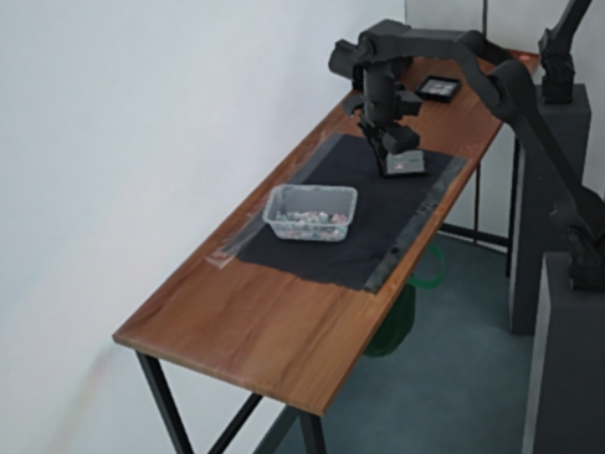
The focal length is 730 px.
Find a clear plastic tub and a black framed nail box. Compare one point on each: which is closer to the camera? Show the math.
Clear plastic tub: pixel (295, 200), depth: about 144.9 cm
Black framed nail box: pixel (425, 90), depth: about 177.9 cm
Depths: 144.9 < 177.9
Closer to the camera: clear plastic tub
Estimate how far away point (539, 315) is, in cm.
137.3
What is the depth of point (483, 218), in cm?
233.6
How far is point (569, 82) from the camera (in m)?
1.669
